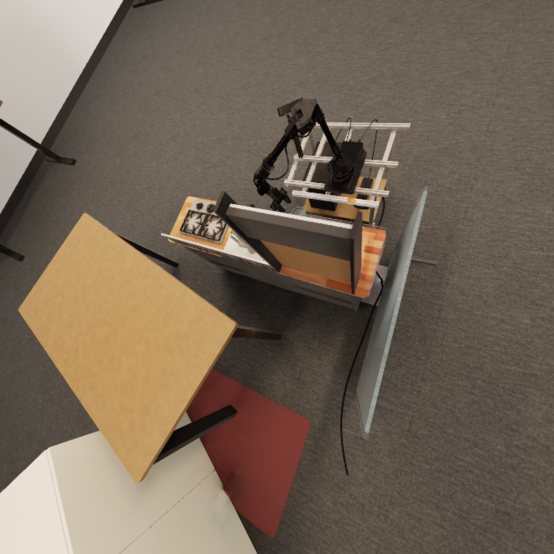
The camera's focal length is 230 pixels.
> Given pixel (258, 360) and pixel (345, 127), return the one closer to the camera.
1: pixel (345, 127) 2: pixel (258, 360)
1
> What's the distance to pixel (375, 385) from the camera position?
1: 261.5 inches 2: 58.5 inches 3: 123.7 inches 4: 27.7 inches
4
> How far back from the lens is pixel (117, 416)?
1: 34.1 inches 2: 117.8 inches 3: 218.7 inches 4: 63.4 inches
1
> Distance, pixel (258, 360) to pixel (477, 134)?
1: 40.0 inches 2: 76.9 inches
2
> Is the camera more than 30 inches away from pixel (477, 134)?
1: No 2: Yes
2
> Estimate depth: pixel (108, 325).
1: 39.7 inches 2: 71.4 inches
1
